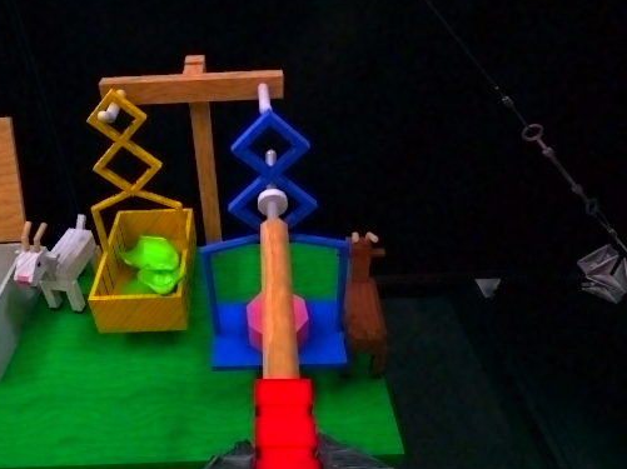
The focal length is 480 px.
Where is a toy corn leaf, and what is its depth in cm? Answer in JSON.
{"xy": [168, 255], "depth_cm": 34.7}
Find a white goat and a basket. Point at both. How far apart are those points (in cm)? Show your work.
White goat: at (70, 250), depth ≈ 33.9 cm
Basket: at (167, 307), depth ≈ 29.9 cm
Offset across the image ≈ 8.2 cm
Depth offset = 33.9 - 29.9 = 4.0 cm
Total distance = sqrt(offset across the image^2 + depth offset^2) = sqrt(8.2^2 + 4.0^2) = 9.1 cm
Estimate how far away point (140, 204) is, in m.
0.497
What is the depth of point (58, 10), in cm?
38.1
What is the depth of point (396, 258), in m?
0.550
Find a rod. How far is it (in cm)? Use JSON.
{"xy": [282, 423], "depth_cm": 12.7}
